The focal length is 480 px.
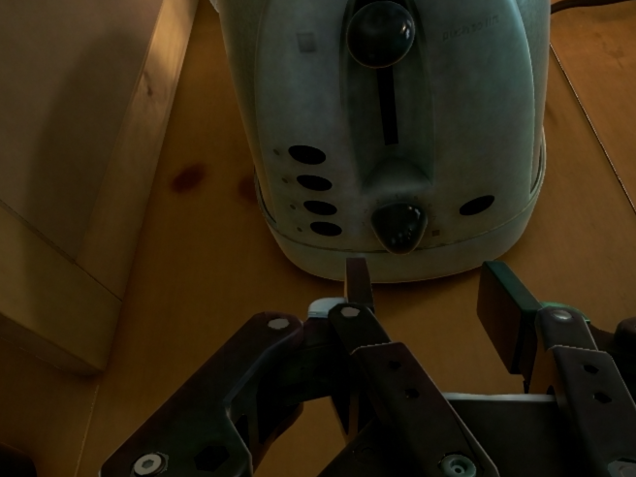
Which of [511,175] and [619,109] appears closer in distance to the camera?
[511,175]

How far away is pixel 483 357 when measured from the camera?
240 millimetres

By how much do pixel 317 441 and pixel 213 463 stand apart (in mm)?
165

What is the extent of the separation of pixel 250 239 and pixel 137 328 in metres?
0.087

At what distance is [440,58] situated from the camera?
0.167 metres

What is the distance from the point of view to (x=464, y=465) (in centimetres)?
7.1

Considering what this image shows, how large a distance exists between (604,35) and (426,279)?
254 mm

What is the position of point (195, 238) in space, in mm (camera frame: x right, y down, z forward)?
(-82, 0, 326)

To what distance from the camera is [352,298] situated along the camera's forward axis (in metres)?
0.137

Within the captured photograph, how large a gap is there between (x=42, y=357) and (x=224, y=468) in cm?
22.7

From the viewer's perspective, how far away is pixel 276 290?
0.288 metres

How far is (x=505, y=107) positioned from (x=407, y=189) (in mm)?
49

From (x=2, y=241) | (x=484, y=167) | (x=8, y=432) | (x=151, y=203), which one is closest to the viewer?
(x=484, y=167)

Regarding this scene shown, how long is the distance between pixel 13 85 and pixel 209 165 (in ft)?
0.459

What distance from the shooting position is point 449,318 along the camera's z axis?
256mm

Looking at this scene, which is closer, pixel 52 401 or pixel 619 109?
pixel 52 401

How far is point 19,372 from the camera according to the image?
290 millimetres

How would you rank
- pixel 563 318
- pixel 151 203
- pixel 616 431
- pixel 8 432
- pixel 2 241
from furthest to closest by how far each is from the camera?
pixel 151 203 > pixel 8 432 > pixel 2 241 > pixel 563 318 > pixel 616 431

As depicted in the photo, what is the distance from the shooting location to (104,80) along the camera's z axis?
327 mm

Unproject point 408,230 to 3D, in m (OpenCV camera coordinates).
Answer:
(0.039, -0.003, 0.207)

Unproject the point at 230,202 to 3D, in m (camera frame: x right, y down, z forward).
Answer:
(-0.061, -0.025, 0.340)

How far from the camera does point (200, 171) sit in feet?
1.198

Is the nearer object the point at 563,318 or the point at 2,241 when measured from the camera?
the point at 563,318
